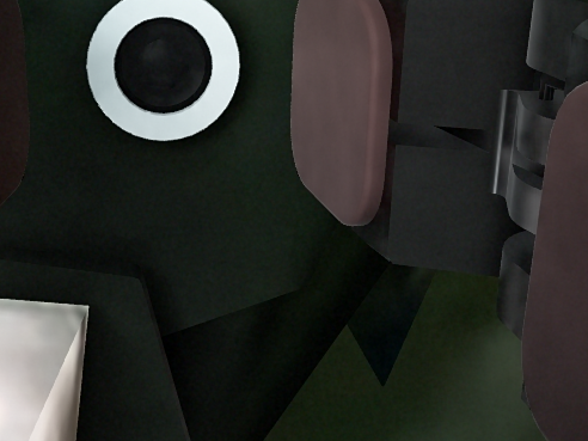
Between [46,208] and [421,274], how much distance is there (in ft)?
0.36

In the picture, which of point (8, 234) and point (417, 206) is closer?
point (417, 206)

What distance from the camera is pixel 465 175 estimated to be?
0.11 meters

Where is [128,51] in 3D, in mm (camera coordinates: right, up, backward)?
(-29, 30, -165)

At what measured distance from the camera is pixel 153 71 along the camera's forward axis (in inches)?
6.53

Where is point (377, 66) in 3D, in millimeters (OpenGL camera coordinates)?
(9, 18, -113)

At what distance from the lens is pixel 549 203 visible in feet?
0.26

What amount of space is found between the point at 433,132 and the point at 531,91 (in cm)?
1.5

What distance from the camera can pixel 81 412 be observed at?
0.608ft

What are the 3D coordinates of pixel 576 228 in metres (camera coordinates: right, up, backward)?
(0.021, -0.001, -0.075)

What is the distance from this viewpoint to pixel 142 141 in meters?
0.18

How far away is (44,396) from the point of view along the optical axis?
0.531 feet

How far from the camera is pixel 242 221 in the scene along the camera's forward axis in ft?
0.61

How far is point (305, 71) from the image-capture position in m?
0.14

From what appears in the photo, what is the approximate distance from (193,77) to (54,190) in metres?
0.04

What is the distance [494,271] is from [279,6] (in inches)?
2.95

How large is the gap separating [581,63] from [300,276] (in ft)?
0.38

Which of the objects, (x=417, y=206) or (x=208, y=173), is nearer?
(x=417, y=206)

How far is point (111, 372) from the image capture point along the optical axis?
0.604ft
